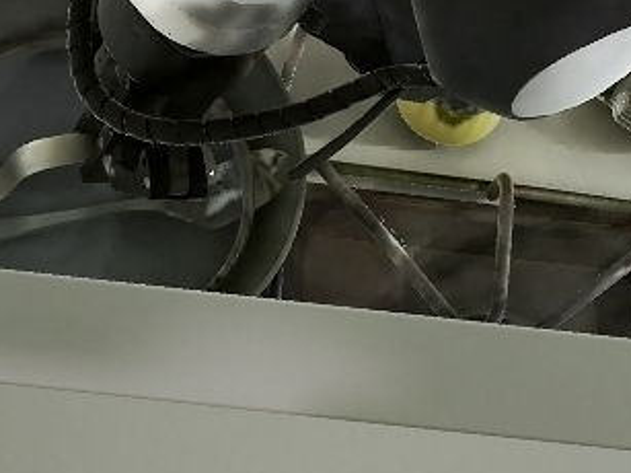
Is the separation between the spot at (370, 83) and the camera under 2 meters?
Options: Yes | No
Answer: Yes
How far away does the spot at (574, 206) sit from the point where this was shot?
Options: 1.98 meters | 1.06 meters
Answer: 1.98 meters
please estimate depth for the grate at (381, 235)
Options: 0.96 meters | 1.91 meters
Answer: 1.91 meters
